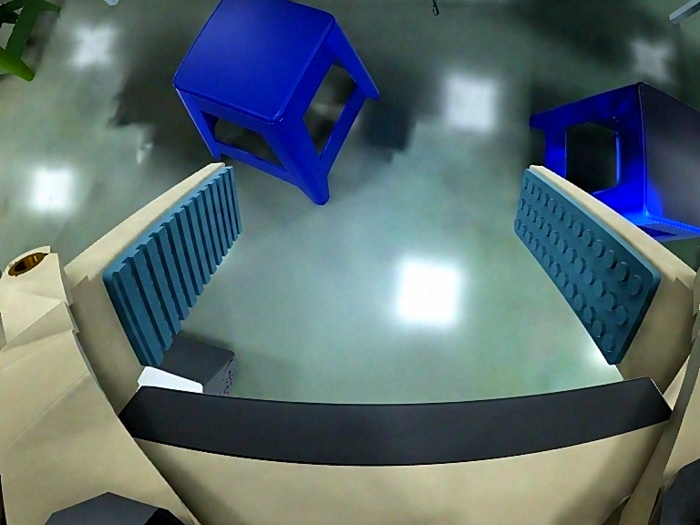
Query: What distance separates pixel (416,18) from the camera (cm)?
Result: 94.6 cm
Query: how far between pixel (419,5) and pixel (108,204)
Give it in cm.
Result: 122.6 cm
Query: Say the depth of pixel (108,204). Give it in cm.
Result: 101.4 cm
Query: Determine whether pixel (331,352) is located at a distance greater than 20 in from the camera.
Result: Yes
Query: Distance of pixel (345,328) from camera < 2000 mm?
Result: Yes
